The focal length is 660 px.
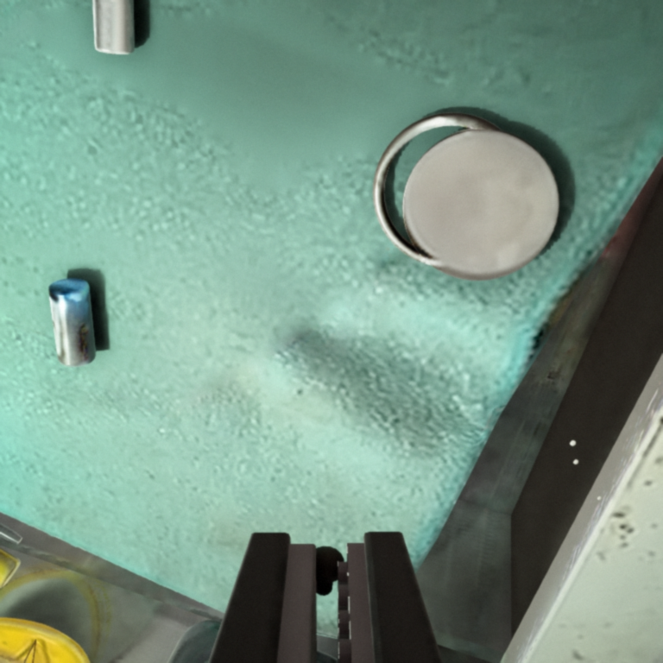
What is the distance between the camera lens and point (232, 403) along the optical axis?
219 mm

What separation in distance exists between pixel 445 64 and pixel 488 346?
3.01 inches

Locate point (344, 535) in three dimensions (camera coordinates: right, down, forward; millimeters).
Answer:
(5, 72, 234)

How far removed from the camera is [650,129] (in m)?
0.15

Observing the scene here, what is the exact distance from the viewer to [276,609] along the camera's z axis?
6.3cm

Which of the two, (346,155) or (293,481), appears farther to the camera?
(293,481)

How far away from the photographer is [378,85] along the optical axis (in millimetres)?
163

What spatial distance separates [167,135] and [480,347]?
0.11 m

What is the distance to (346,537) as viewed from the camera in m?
0.23

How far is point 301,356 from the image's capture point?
0.20 m

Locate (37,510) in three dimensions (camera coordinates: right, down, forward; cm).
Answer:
(-11.9, 7.2, 26.7)

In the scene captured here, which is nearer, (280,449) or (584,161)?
(584,161)

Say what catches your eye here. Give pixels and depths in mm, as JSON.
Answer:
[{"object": "silver metal disc", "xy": [479, 183], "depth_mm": 164}, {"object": "small metal cylinder", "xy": [64, 315], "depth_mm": 204}]

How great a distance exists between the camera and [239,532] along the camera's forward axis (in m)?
0.24

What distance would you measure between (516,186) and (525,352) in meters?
0.05

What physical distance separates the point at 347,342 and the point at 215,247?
0.05m

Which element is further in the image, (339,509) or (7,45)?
(339,509)

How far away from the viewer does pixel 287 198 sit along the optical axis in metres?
0.18
